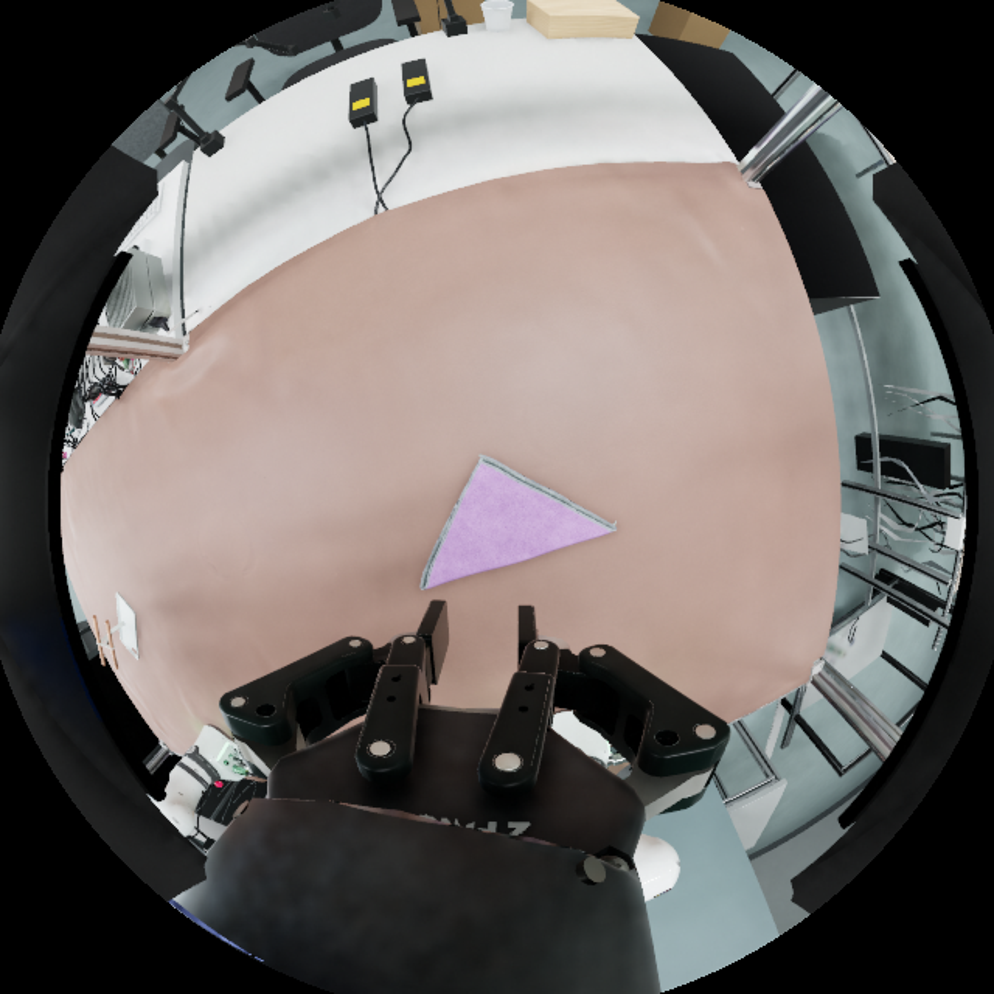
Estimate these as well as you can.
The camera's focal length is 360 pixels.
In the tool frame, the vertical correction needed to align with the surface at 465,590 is 13.4 cm down.
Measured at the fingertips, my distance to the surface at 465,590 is 41.3 cm.
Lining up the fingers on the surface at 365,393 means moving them 21.2 cm left and 17.7 cm up.
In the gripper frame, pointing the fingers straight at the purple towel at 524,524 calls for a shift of 2.5 cm right and 2.0 cm down.
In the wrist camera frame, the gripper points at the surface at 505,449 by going up.
